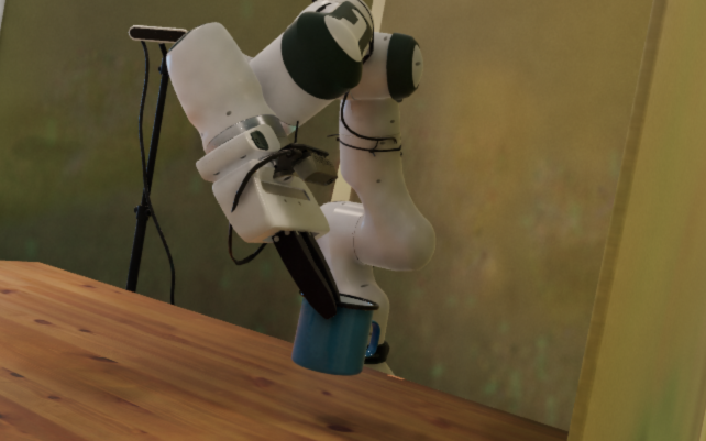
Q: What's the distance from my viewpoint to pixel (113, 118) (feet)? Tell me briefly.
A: Estimated at 6.6 ft.
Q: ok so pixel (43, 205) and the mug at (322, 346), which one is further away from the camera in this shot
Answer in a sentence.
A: Pixel (43, 205) sits farther back.
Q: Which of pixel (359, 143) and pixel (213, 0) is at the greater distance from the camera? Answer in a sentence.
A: The more distant is pixel (213, 0).
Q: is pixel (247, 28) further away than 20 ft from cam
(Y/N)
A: N
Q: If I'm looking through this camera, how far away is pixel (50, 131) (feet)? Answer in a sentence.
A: The depth is 6.6 ft.
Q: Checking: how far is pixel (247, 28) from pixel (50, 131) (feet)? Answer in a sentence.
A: It's about 1.8 ft.
